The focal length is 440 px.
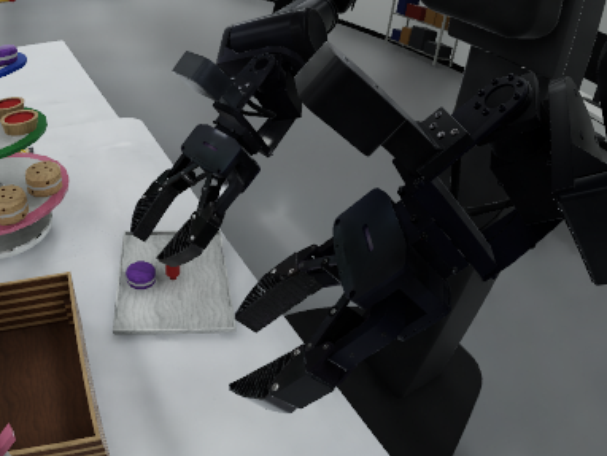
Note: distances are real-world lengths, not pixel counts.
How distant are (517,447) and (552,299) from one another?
908mm

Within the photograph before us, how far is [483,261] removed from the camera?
0.265m

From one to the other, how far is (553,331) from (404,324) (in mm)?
1833

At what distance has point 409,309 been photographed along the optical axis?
0.267 meters

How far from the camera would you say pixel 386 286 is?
239 millimetres

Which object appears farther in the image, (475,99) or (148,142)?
(148,142)

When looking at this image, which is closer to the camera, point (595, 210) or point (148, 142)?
point (595, 210)

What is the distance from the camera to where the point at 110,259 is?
542mm

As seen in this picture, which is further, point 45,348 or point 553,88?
point 45,348

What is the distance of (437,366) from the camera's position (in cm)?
99.8

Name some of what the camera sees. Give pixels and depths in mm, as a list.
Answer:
- tart (13,129): 448 mm
- round baked treat (5,212): 441 mm

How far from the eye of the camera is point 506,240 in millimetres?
279

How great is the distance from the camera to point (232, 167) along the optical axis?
19.16 inches

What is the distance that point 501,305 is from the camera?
1791 millimetres

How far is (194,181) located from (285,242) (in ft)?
4.504

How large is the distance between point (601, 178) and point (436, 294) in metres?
0.119

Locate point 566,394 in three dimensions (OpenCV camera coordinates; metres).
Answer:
(1.025, 0.628, 1.418)

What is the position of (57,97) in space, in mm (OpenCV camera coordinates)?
(-687, -374, 1077)
